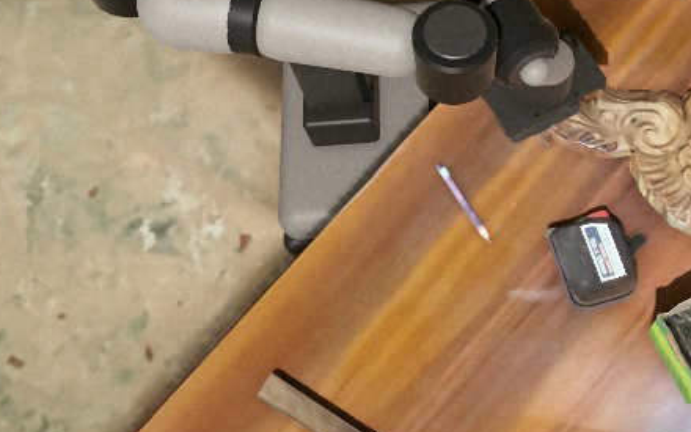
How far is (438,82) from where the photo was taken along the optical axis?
70.0cm

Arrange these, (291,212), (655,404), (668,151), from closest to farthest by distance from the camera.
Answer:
(655,404)
(668,151)
(291,212)

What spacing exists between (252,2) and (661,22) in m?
0.497

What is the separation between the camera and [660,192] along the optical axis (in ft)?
3.002

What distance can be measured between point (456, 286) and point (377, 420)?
5.85 inches

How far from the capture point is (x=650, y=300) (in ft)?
2.944

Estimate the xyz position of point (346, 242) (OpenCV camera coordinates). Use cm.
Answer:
(0.1, 2.7, 96.0)

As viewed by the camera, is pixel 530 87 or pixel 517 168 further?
pixel 517 168

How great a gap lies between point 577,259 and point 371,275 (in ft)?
0.660

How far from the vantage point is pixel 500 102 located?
32.86 inches

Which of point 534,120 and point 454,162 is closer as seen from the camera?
point 534,120

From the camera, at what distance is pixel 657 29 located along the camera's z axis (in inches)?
39.01

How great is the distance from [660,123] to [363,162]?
83.7 centimetres

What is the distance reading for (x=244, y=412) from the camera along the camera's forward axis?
0.918 meters

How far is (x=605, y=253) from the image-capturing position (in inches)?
34.98

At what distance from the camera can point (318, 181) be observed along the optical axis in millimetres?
1728

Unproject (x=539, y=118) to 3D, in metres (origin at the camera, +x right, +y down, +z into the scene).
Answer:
(0.171, -0.086, 0.826)
